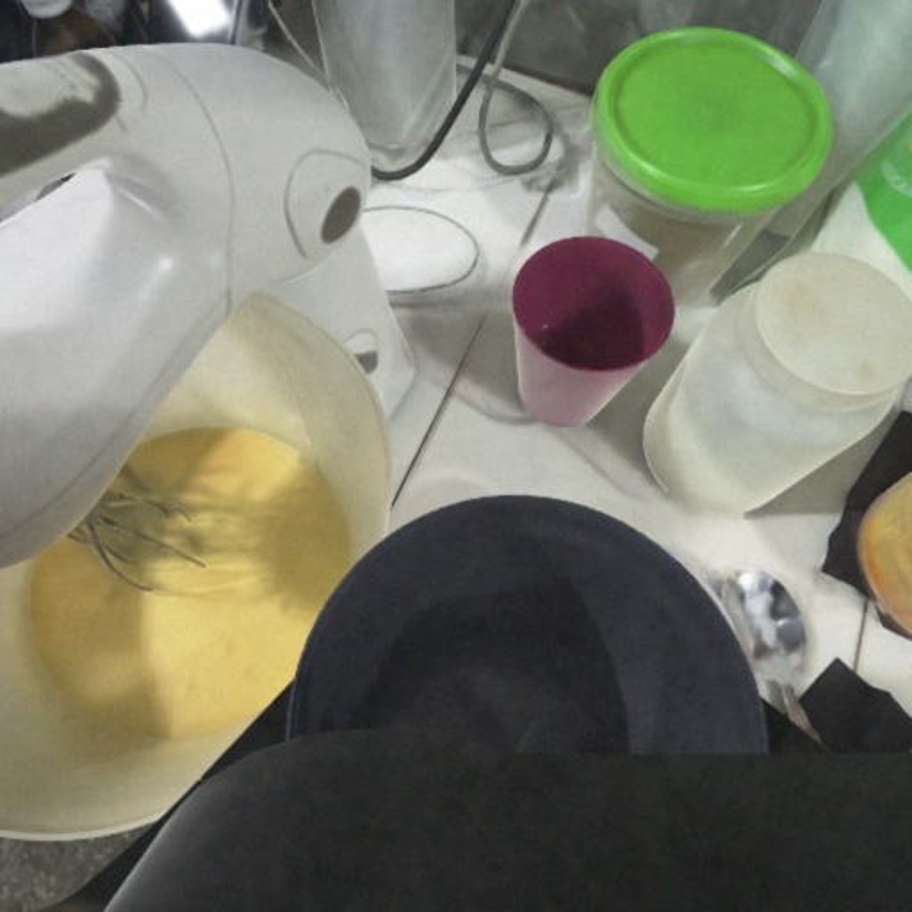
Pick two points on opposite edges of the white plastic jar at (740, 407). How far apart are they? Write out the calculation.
True span ≈ 8.9 cm
Endpoints: (682, 361), (817, 468)
Apparent span = √((817 - 682)² + (468 - 361)²) = 172 px
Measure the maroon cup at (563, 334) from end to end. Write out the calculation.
True span ≈ 10.3 cm
Endpoints: (518, 382), (642, 252)
Apparent span = √((642 - 518)² + (382 - 252)²) = 180 px
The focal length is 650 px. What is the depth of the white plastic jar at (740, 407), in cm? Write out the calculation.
Distance = focal length × true span / apparent span = 650 × 8.9 / 172 = 33.6 cm
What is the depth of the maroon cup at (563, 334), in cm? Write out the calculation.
Distance = focal length × true span / apparent span = 650 × 10.3 / 180 = 37.2 cm
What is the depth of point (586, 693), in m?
0.18
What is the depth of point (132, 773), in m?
0.28
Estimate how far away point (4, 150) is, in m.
0.17
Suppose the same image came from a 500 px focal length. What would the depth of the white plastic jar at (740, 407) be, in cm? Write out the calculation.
Distance = focal length × true span / apparent span = 500 × 8.9 / 172 = 25.9 cm
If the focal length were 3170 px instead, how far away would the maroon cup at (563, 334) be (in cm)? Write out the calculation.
Distance = focal length × true span / apparent span = 3170 × 10.3 / 180 = 181.4 cm
